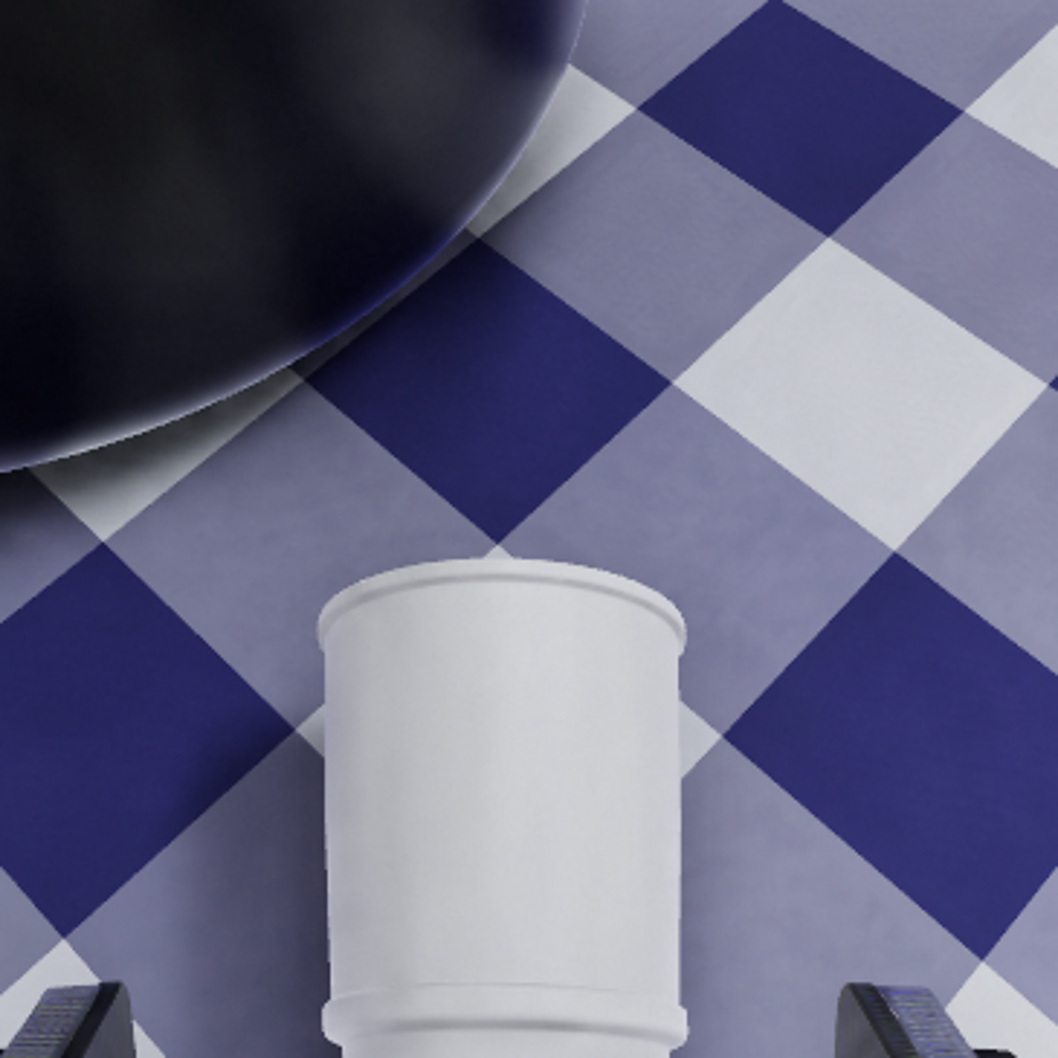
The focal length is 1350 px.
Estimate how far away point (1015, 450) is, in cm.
20.8
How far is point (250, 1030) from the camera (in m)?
0.17
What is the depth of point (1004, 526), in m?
0.20
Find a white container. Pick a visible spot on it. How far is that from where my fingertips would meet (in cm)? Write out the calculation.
Where the fingertips would meet: pixel (489, 1043), depth ≈ 12.2 cm
White container: pixel (494, 995), depth ≈ 13.3 cm
Ahead = object depth − fingertip depth = 13.3 − 12.2 = 1.1 cm
Right of the fingertips ≈ 0.0 cm
Down from the fingertips ≈ -0.1 cm
Distance = √(ahead² + right² + down²) = √(1.1² + 0.0² + (-0.1)²) = 1.1 cm
